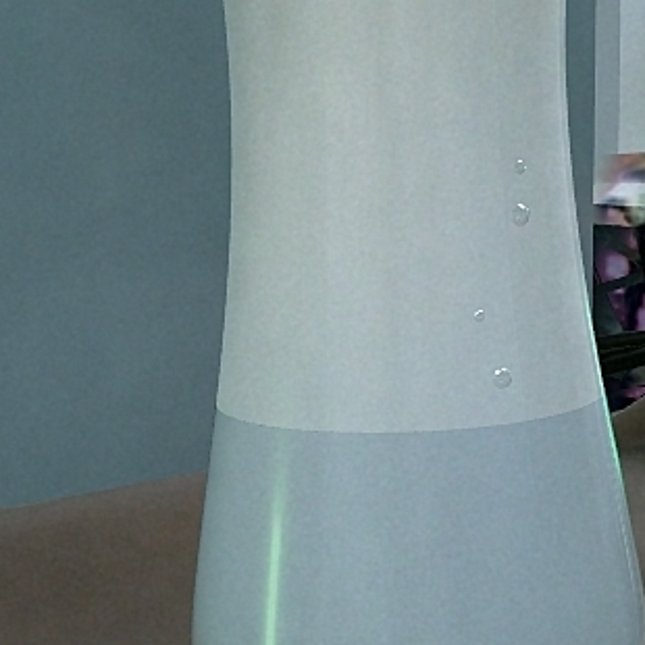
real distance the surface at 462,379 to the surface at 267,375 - 0.03 m
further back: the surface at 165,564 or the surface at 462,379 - the surface at 165,564
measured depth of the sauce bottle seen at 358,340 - 0.29 m
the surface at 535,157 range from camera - 0.30 m
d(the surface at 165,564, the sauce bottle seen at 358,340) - 0.42 m
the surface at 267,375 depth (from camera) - 0.30 m
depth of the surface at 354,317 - 0.29 m
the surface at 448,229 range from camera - 0.29 m
